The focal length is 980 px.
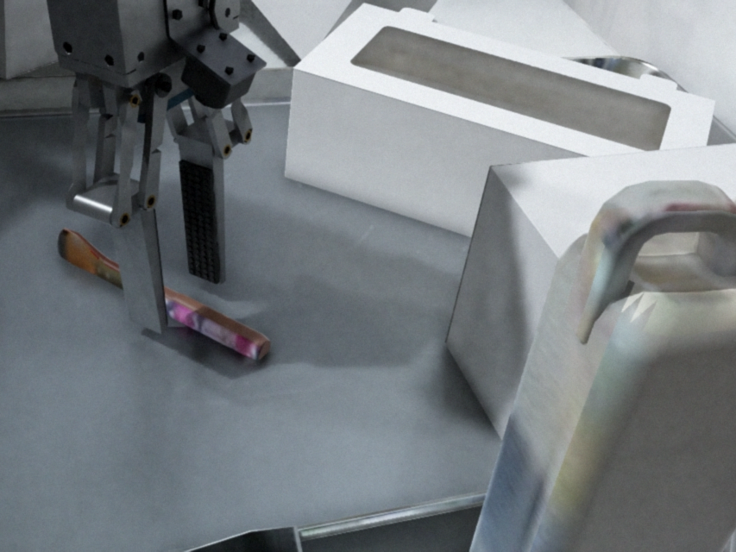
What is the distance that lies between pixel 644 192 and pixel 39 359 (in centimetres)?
32.9

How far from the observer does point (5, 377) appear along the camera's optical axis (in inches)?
19.10

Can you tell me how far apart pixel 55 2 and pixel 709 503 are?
328mm

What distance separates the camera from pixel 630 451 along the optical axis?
1.078 feet

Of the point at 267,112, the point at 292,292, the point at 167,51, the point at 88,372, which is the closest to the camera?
the point at 167,51

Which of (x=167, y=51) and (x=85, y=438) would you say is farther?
(x=85, y=438)

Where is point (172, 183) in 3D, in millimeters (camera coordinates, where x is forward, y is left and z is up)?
(635, 127, 60)

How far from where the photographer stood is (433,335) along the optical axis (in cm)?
55.0

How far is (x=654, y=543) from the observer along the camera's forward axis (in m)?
0.375

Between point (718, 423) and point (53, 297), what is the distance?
358mm

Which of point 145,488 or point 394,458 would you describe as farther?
point 394,458

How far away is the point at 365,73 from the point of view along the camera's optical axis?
24.16 inches

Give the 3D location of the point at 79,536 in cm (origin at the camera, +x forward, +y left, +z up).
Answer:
(41.9, 12.4, -11.2)

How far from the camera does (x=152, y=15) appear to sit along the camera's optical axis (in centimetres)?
40.8

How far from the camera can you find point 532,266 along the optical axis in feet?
1.456

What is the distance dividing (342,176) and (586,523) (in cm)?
34.0

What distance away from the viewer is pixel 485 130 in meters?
0.584
